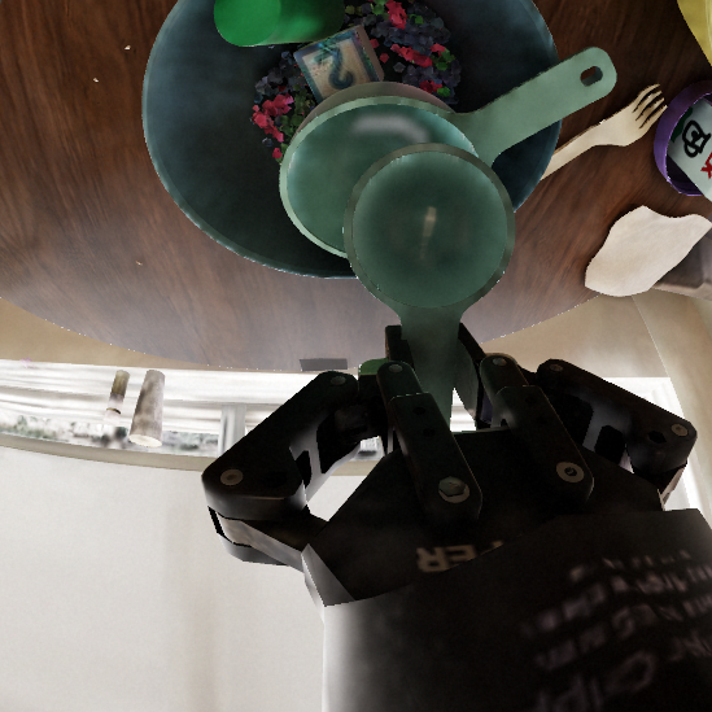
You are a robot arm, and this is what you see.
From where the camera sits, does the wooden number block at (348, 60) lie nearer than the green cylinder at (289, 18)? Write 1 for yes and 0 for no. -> 0
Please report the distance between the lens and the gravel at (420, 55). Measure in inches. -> 6.2 inches
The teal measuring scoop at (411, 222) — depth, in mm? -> 161 millimeters
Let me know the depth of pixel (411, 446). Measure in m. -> 0.086 meters
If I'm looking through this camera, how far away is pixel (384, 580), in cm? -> 6.1 centimeters
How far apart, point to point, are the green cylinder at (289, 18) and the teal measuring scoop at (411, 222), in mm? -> 96 millimeters
